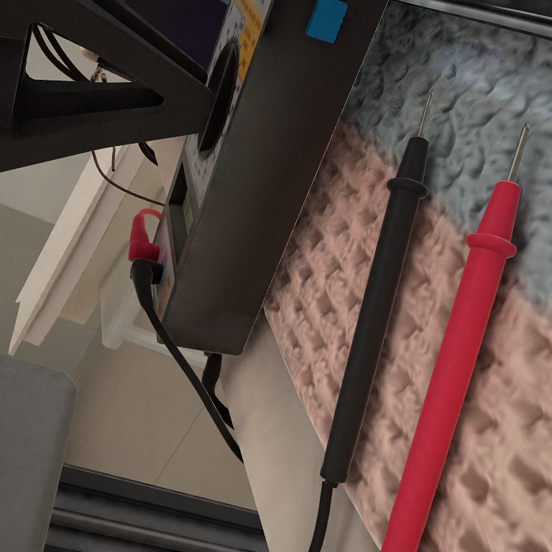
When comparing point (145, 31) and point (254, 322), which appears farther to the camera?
point (254, 322)

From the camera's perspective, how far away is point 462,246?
19.5 cm

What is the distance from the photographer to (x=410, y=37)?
257 millimetres

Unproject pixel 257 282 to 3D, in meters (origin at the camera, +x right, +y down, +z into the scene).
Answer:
(-0.006, 0.002, 0.270)

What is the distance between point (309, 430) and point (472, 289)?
0.275 feet

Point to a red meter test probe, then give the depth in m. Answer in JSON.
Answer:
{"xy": [425, 475], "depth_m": 0.167}

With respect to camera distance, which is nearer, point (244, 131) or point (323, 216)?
point (244, 131)

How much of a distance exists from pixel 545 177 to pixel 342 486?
0.10 m

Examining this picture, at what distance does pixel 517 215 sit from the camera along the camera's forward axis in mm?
180

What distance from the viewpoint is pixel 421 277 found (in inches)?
8.15

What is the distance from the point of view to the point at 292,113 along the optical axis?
0.24m

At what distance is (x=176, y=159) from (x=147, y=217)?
2.653 feet

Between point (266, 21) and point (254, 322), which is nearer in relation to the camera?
point (266, 21)

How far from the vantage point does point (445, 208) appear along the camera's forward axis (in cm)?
20.7

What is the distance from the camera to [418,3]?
23.1cm

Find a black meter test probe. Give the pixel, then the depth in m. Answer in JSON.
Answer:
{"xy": [407, 185], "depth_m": 0.209}

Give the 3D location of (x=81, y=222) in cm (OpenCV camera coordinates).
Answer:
(-27.5, -7.6, 108.8)

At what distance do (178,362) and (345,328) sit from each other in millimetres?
68

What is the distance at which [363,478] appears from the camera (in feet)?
0.65
